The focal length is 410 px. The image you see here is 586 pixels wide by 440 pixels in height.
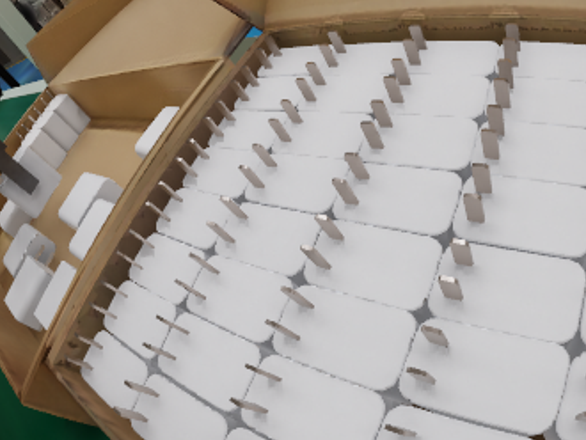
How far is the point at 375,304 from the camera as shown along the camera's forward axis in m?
0.137

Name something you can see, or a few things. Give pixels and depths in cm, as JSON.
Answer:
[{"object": "white charger", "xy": [13, 196], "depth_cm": 32.6}]

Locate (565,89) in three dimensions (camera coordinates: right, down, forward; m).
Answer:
(0.115, -0.055, 0.142)

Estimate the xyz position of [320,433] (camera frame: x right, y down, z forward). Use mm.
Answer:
(7, 70, 121)

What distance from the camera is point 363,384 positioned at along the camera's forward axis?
124 millimetres

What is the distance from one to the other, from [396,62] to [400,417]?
0.149 m

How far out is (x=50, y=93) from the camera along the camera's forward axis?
0.477 meters

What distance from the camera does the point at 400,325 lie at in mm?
129

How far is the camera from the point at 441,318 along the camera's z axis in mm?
123

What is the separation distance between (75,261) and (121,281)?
157 millimetres

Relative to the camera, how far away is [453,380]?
0.364ft

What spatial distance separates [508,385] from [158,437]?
132 mm

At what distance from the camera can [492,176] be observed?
14.0 cm

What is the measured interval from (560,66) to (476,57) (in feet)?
0.138

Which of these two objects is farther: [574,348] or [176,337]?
[176,337]

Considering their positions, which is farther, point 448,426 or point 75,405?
point 75,405

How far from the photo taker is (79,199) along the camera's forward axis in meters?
0.323
